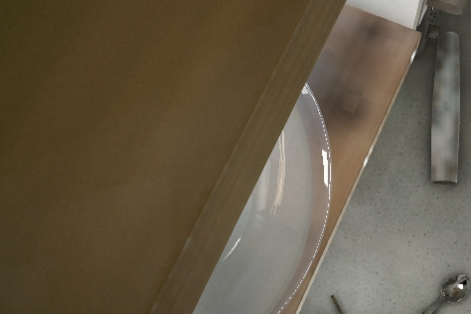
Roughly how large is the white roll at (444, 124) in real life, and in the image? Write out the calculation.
Real size ≈ 28.3 cm
Edges: (443, 184), (448, 31)
Size in the image = √((448 - 443)² + (184 - 31)²) = 153 px
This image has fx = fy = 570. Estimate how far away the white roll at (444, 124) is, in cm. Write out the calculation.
Distance from the camera = focal length × real size / size in the image = 570 × 28.3 / 153 = 105.4 cm
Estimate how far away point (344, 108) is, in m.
0.499
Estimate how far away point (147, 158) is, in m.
0.128
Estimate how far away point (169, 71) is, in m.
0.135
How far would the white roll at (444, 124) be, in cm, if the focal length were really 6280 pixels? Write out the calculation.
Distance from the camera = focal length × real size / size in the image = 6280 × 28.3 / 153 = 1161.6 cm
